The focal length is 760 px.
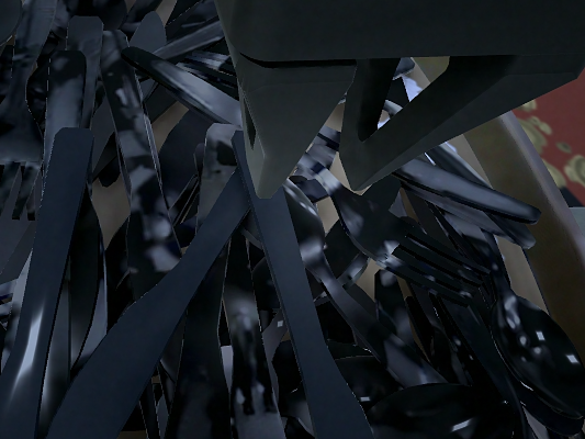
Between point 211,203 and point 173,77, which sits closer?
point 211,203

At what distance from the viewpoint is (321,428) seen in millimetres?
204

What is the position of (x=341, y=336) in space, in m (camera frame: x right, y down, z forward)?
(0.019, 0.044, 0.287)

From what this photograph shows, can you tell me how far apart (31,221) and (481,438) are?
6.90 inches

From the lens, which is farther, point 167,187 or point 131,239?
point 167,187

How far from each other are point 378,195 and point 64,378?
0.14 meters

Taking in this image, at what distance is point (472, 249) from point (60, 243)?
15.9 centimetres

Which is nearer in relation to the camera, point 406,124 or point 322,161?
point 406,124

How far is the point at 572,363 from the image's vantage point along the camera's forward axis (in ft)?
0.92

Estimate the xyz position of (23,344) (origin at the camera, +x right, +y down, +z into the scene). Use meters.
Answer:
(-0.075, 0.035, 0.211)

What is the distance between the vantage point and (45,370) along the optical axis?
20.8 centimetres

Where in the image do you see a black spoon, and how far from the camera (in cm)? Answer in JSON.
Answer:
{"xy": [518, 327], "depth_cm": 28.9}

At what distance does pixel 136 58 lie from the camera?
295 millimetres

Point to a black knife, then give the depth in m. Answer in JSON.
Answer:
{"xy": [337, 420], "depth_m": 0.207}

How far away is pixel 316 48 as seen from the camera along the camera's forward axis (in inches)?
4.83

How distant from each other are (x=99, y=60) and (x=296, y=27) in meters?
0.20

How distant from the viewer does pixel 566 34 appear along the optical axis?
13.6 cm

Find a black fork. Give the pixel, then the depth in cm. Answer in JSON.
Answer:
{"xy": [20, 139], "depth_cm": 28.2}

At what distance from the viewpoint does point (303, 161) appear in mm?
277

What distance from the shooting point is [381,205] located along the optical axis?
0.947 ft
